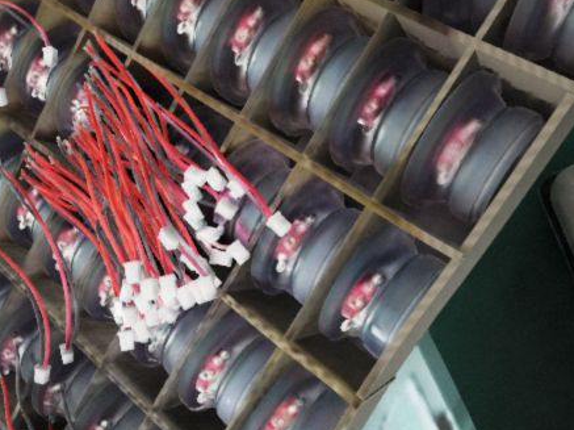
Input: From the camera, how far is point 183,15? A rough figure will do.
Output: It's 24 cm away.
Input: the depth at point 19,61? A rough figure will do.
Output: That's 27 cm.
Input: How much distance lies between point 553,275 and point 19,61, point to point? A rough figure will do.
Output: 83 cm or so.
Input: Compared with point 447,168, is point 263,171 farther from the camera?
Output: yes
